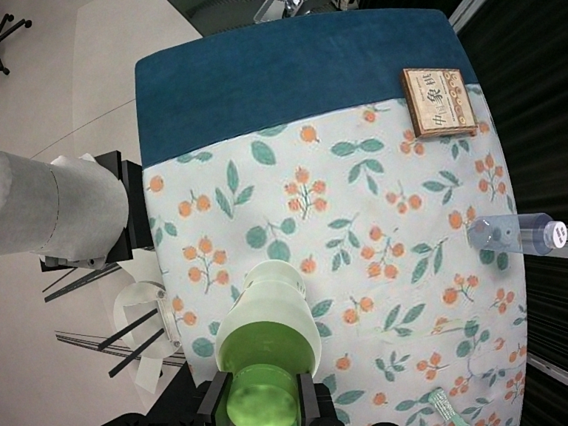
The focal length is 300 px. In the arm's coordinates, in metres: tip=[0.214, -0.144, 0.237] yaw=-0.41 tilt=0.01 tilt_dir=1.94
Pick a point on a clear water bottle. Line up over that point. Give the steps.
Clear water bottle: at (523, 233)
Going straight down, the gripper lands at: (276, 294)
Offset right in the image ≈ 0.299 m
Offset up in the image ≈ 0.062 m
Image right, in the arm's axes = (cos(yaw), sin(yaw)) = (cos(-0.41), sin(-0.41)) = (0.917, -0.399)
Image up, in the arm's axes = (-sin(yaw), cos(yaw)) = (0.399, 0.917)
Move = offset right × image right + offset up × image up = 0.299 × (0.917, -0.399) + 0.062 × (0.399, 0.917) = (0.299, -0.062) m
Target = tip + move = (0.214, -0.144) + (0.299, -0.062) = (0.513, -0.206) m
Length of the move = √(0.299² + (-0.062)²) = 0.305 m
Lined up before the move (within 0.02 m)? 0.305 ≥ 0.02, so no
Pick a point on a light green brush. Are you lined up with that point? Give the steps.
Light green brush: at (436, 394)
Going straight down, the gripper lands at: (276, 294)
Offset right in the image ≈ 0.265 m
Offset up in the image ≈ -0.216 m
Image right, in the arm's axes = (cos(yaw), sin(yaw)) = (cos(-0.41), sin(-0.41)) = (0.917, -0.399)
Image up, in the arm's axes = (-sin(yaw), cos(yaw)) = (0.399, 0.917)
Move = offset right × image right + offset up × image up = 0.265 × (0.917, -0.399) + (-0.216) × (0.399, 0.917) = (0.157, -0.304) m
Target = tip + move = (0.214, -0.144) + (0.157, -0.304) = (0.371, -0.448) m
Length of the move = √(0.157² + (-0.304)²) = 0.342 m
Lined up (within 0.02 m)? 0.342 ≥ 0.02, so no
